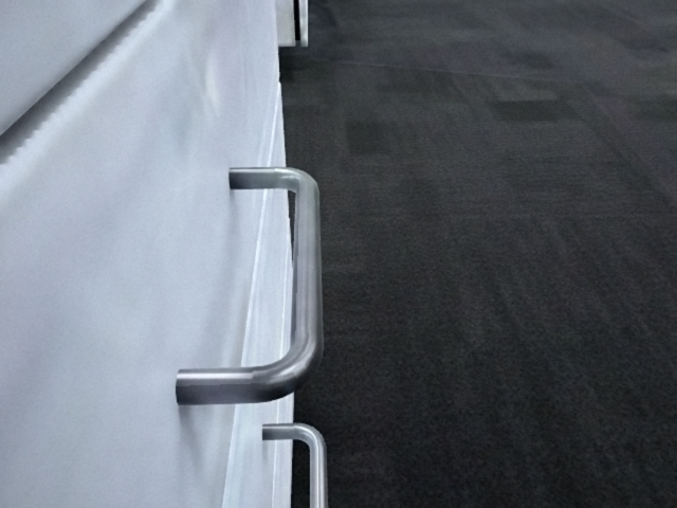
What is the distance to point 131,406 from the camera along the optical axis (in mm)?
98

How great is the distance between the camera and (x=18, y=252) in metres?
0.06

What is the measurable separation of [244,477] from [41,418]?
0.17 meters

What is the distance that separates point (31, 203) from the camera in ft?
0.22

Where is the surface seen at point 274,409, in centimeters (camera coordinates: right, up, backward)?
(-4.0, -9.8, -36.9)

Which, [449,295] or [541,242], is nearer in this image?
[449,295]

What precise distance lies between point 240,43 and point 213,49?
74 millimetres

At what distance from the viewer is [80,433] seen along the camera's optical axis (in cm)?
7.8

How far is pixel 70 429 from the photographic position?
0.244 feet

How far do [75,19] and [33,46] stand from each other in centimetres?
1.4

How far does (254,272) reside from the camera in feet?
0.95

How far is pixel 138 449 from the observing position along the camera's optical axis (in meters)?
0.10

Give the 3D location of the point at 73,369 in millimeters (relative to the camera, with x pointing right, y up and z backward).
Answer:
(-34, -15, -76)

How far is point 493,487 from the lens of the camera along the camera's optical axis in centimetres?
64.1

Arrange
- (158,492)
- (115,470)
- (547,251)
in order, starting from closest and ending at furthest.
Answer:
(115,470) < (158,492) < (547,251)

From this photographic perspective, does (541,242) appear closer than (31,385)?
No

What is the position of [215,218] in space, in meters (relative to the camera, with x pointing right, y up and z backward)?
(-0.038, 0.011, -0.181)

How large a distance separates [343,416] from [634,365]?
1.322 ft

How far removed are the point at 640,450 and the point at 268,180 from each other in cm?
65.3

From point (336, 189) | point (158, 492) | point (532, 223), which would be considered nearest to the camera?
point (158, 492)

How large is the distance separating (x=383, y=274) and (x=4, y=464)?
35.83 inches

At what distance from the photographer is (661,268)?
3.191 feet

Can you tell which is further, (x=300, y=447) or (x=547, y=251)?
(x=547, y=251)
